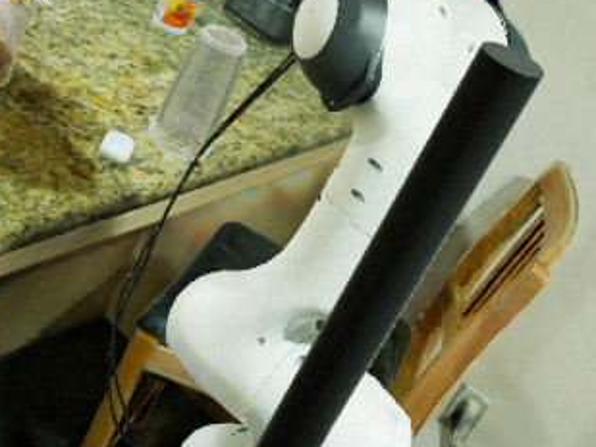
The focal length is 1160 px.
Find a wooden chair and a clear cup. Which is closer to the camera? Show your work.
Wooden chair: at (544, 241), depth ≈ 186.7 cm
Clear cup: at (205, 64), depth ≈ 165.6 cm
Comparison: 165.6 < 186.7
Answer: clear cup
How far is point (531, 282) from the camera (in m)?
1.677
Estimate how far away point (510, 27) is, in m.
1.011
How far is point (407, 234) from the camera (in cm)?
46.6
